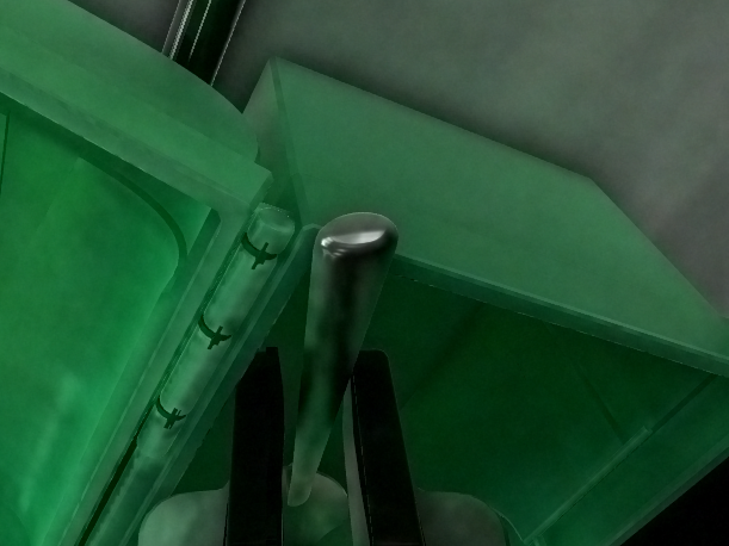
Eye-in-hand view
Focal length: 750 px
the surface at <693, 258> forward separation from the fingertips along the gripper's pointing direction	43 mm.
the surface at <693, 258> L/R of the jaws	Right.
